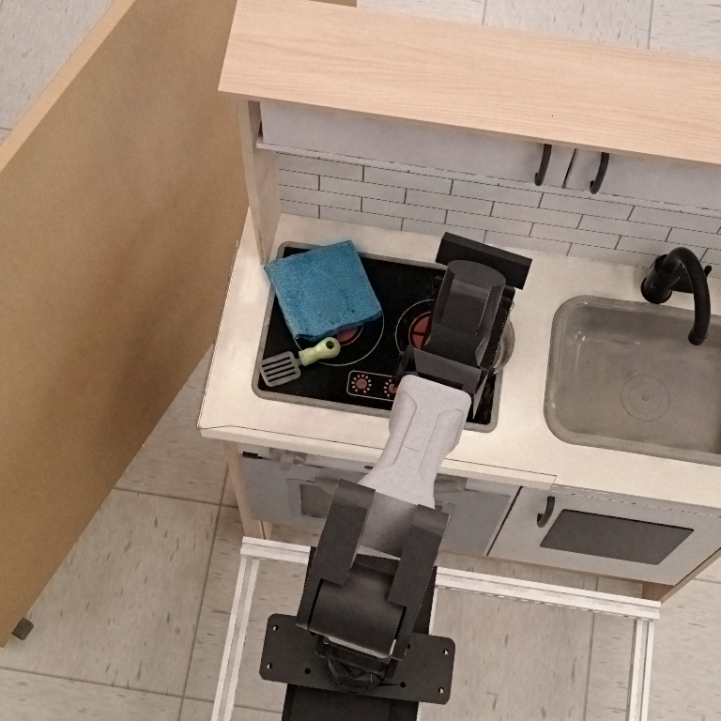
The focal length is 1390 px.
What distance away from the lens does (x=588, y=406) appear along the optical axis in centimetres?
164.4

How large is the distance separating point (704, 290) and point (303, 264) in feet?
1.496

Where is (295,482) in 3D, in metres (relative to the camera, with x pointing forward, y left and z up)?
(1.726, 0.081, -0.151)

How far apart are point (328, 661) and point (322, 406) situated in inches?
11.33

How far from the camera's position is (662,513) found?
1624mm

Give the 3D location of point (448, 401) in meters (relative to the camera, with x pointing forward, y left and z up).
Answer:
(1.210, -0.077, -0.036)

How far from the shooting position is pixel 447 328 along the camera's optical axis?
1.285 metres

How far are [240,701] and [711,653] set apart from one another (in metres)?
0.732

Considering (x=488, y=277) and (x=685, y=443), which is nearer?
(x=488, y=277)

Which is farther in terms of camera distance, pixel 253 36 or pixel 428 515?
pixel 253 36

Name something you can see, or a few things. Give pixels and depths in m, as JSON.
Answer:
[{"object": "cabinet door", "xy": [590, 521], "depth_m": 1.695}, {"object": "blue folded cloth", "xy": [332, 283], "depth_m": 1.607}, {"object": "slotted spatula", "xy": [317, 352], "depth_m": 1.568}]

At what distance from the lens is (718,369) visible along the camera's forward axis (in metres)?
1.662

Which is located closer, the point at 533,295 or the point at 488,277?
the point at 488,277

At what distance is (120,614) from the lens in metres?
2.159

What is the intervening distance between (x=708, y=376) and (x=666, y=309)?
0.111m

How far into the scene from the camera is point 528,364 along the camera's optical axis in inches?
62.65

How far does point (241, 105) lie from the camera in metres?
1.292

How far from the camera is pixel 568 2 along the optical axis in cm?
256.9
